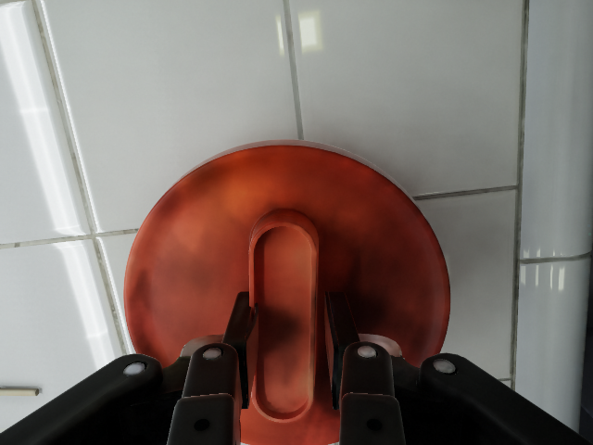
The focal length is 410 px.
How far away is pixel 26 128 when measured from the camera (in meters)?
0.196

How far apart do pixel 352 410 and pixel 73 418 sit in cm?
5.7

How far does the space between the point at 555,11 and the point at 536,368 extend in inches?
7.20

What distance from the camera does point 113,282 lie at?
0.218 m

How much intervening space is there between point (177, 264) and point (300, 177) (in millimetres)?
55

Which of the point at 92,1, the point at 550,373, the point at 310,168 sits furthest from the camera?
the point at 550,373

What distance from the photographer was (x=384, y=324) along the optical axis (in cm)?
15.5

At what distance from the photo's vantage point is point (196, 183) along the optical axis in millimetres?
142

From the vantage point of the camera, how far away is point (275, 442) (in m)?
0.166

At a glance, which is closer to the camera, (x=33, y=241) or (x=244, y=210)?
(x=244, y=210)

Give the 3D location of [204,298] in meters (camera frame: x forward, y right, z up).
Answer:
(0.154, -0.034, -0.028)

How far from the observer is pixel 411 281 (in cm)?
15.1

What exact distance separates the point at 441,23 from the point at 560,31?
0.053 meters

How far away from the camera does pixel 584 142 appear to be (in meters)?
0.196

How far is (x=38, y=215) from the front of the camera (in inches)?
8.18

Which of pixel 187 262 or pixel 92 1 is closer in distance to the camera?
pixel 187 262

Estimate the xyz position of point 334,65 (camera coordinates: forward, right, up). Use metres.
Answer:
(0.189, 0.017, 0.072)
